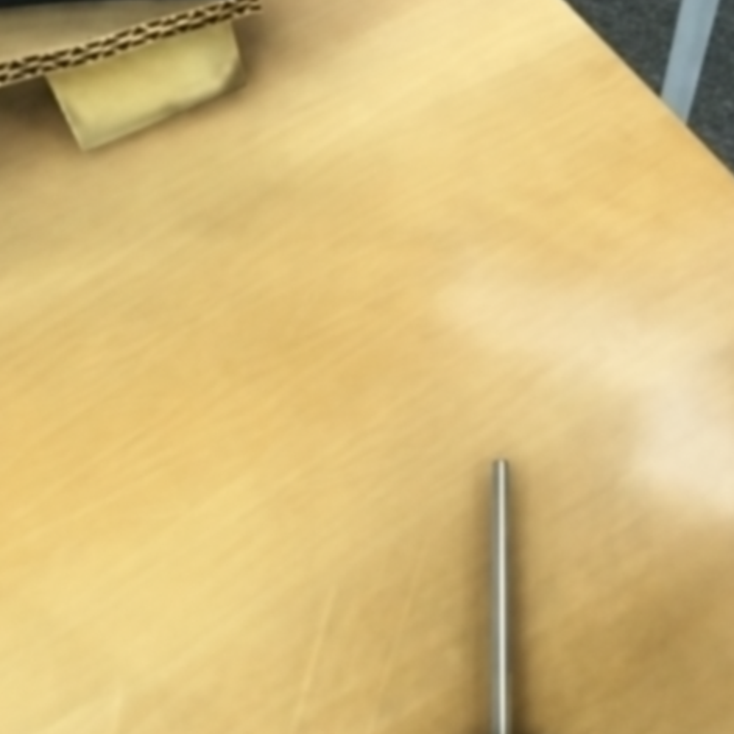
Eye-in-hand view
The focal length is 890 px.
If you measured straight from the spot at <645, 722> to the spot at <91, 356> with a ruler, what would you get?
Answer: 192 millimeters
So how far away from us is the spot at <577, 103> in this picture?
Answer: 307 millimeters
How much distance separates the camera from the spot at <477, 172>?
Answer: 298 millimeters
